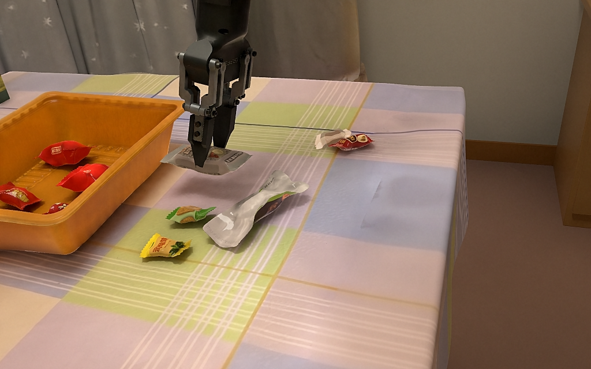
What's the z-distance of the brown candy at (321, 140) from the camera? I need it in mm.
approx. 635 millimetres
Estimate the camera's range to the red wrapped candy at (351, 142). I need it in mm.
approx. 607 millimetres
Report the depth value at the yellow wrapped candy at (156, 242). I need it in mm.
approx. 485 millimetres
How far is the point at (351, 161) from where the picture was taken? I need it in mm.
approx. 595 millimetres
